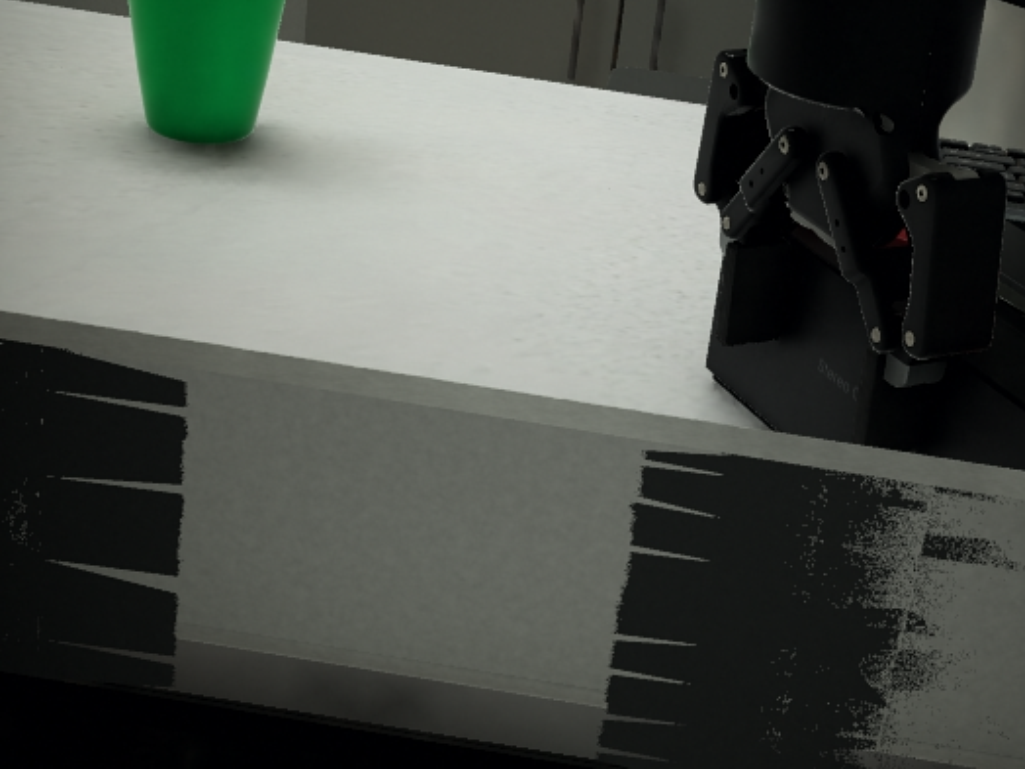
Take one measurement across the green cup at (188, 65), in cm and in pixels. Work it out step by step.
Physical size ≈ 6.2 cm
Edges: (136, 65), (269, 65)
Apparent size = 269 - 136 = 133 px
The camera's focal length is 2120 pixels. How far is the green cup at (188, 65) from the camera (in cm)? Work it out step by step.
Distance = focal length · physical size / apparent size = 2120 · 6.2 / 133 = 98.8 cm
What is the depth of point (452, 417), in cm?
58.2
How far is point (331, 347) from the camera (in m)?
0.828
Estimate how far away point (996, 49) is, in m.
1.359
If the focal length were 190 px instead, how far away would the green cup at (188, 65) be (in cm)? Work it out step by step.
Distance = focal length · physical size / apparent size = 190 · 6.2 / 133 = 8.9 cm
